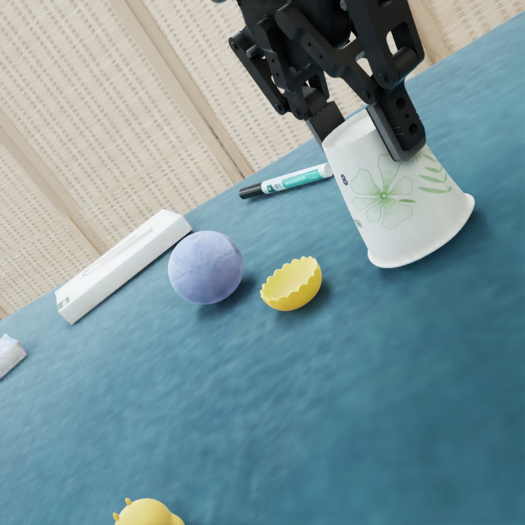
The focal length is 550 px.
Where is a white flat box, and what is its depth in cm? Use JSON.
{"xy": [152, 238], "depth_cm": 69.0}
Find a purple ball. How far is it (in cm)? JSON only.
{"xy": [209, 273], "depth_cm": 43.6}
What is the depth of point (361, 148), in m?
0.311
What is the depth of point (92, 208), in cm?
142.4
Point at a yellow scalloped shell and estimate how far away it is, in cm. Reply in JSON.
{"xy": [284, 281], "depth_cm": 41.1}
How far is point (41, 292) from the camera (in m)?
1.633
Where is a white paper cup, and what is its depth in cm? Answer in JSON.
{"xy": [402, 232], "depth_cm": 32.8}
